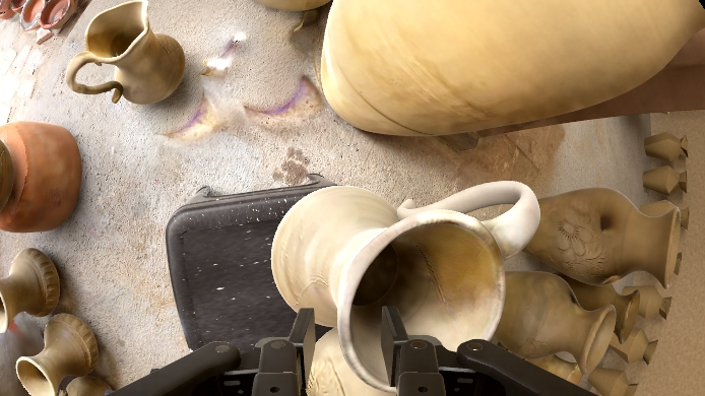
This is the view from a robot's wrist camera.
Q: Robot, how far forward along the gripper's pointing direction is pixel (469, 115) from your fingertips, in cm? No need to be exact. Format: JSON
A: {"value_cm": 21}
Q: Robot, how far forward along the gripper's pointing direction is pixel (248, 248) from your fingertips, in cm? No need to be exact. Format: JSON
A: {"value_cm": 23}
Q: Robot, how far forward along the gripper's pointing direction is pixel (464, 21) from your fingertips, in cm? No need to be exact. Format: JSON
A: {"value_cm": 8}
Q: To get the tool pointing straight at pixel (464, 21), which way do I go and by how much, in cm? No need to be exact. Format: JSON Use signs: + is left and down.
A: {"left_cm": -10, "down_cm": -22}
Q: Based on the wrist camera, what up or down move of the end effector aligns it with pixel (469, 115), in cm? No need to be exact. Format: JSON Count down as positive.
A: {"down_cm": -17}
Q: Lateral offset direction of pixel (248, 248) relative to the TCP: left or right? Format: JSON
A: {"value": "left"}
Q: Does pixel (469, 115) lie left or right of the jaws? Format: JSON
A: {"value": "right"}
